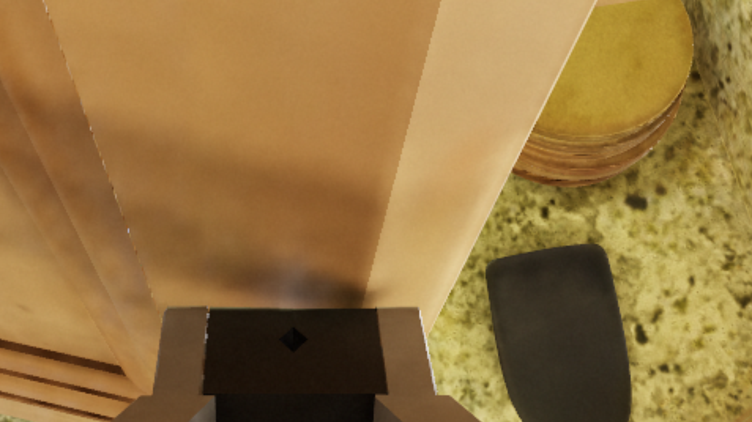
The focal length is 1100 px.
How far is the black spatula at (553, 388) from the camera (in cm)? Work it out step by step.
Real span ≈ 9.1 cm
Edge pixels: (509, 397), (630, 375)
Span in the image = sqrt((630 - 509)^2 + (397 - 375)^2) = 123 px
Depth = focal length * real span / span in the image = 1100 * 9.1 / 123 = 81.4 cm
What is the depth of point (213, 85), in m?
0.084
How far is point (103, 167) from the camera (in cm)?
11.1
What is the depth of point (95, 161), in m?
0.110
